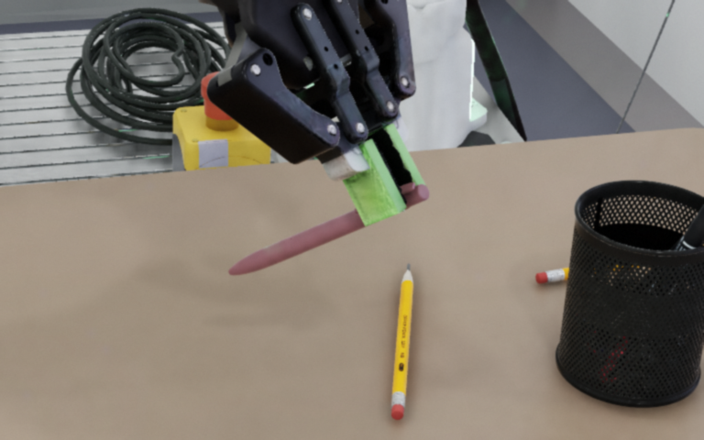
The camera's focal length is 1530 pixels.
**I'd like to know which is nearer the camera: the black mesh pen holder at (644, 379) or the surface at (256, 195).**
the black mesh pen holder at (644, 379)

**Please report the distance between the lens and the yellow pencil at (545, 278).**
about 95.6 cm

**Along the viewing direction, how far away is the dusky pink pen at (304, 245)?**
about 76.6 cm

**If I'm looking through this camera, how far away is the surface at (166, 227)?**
about 100.3 cm

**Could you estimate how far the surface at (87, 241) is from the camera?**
about 98.3 cm

